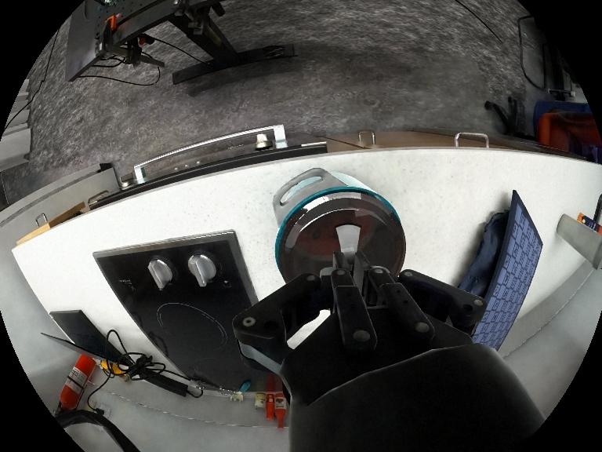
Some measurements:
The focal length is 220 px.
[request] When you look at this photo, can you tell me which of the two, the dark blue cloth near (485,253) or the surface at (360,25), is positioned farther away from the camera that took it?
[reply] surface at (360,25)
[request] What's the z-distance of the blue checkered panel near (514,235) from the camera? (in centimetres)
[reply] 23.3
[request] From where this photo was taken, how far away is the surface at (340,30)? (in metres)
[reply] 0.767
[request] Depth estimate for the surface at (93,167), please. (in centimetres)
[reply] 79.7
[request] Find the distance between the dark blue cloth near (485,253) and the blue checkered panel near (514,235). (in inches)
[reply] 2.8
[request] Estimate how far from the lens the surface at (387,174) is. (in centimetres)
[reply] 23.3
